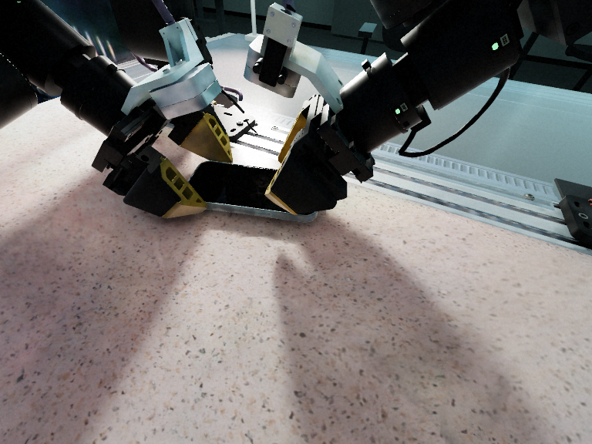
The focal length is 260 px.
**Question:** Camera-to-light blue phone case at (279, 215) range (meters)?
**Answer:** 0.261 meters

**Question:** Camera-to-spot at (214, 252) range (meters)?
**Answer:** 0.236 meters

**Question:** Camera-to-spot at (401, 283) range (meters)?
**Answer:** 0.223 meters

**Question:** Camera-to-spot at (495, 205) range (meters)?
**Answer:** 0.301 meters

**Question:** Camera-to-spot at (8, 203) range (meters)?
**Answer:** 0.265 meters

**Question:** Camera-to-spot at (346, 172) range (meters)?
**Answer:** 0.196 meters

**Question:** Find out if the spot at (169, 234) is farther than 0.2 meters from the camera
**Answer:** yes

**Question:** Estimate the distance that separates the spot at (169, 234) and the light blue phone case at (279, 215). [meters]
**Answer:** 0.108 meters

